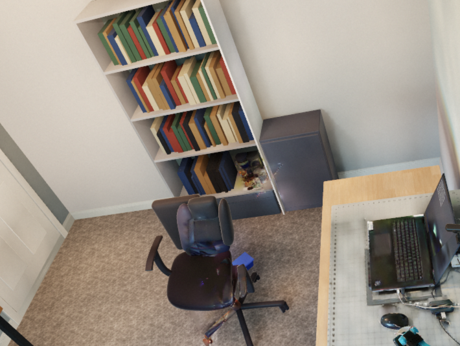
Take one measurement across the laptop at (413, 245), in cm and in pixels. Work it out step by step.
Actual size ≈ 43.6 cm
Edges: (370, 273), (455, 219)
Size in pixels = √((455 − 370)² + (273 − 219)²) = 101 px
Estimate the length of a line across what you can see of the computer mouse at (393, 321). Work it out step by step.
Actual size ≈ 10.9 cm
Edges: (380, 321), (408, 321)
Size in pixels = 408 − 380 = 28 px
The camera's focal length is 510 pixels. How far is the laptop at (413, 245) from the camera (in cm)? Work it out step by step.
Depth = focal length × actual size / size in pixels = 510 × 43.6 / 101 = 220.2 cm
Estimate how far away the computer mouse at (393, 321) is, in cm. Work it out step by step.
Depth = focal length × actual size / size in pixels = 510 × 10.9 / 28 = 198.5 cm
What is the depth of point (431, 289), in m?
2.068
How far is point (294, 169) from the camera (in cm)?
363.2
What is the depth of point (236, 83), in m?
3.226
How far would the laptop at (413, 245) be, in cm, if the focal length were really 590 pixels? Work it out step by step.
Depth = focal length × actual size / size in pixels = 590 × 43.6 / 101 = 254.7 cm
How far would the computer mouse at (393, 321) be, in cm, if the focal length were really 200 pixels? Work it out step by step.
Depth = focal length × actual size / size in pixels = 200 × 10.9 / 28 = 77.9 cm
